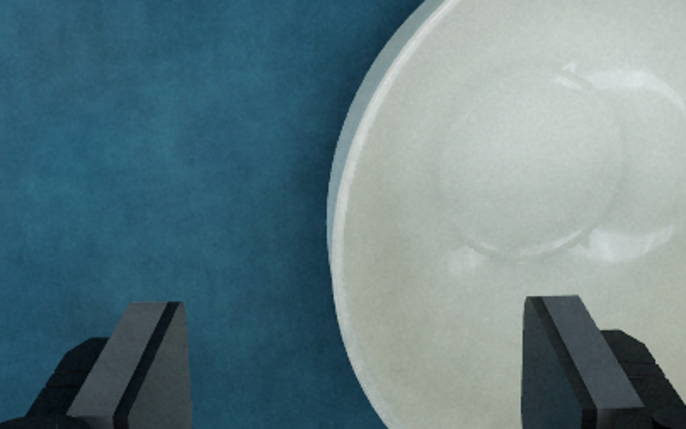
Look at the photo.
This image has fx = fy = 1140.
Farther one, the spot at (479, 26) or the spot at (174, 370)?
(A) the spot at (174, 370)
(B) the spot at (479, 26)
(B)
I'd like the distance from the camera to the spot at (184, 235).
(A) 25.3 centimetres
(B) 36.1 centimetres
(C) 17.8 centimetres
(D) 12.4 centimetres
(A)
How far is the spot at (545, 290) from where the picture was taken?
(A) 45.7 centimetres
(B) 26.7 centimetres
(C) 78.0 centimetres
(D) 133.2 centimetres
(B)
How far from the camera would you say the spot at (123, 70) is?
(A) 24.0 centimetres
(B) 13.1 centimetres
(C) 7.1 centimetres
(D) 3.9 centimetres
(A)
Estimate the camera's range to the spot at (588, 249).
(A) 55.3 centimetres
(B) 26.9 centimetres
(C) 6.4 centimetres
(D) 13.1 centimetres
(B)
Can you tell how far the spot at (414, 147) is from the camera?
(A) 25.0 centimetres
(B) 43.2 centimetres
(A)
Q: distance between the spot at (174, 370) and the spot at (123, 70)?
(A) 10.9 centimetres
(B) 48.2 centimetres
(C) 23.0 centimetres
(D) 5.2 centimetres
(A)
